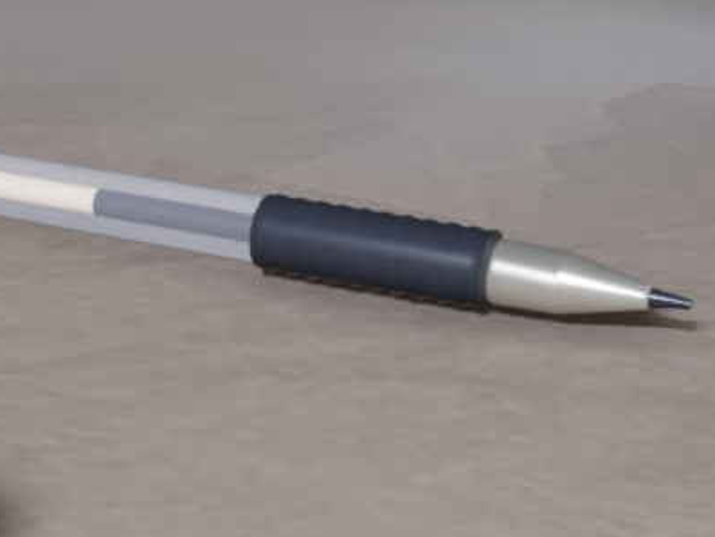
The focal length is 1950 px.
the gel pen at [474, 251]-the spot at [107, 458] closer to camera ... The spot at [107, 458].
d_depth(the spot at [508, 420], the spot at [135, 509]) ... 3.0 centimeters.
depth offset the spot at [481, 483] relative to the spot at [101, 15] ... -25.4 centimeters.
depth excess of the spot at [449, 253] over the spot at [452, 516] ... 5.7 centimeters.
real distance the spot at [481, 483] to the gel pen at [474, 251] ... 5.4 centimeters.
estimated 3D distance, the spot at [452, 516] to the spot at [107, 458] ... 3.5 centimeters.
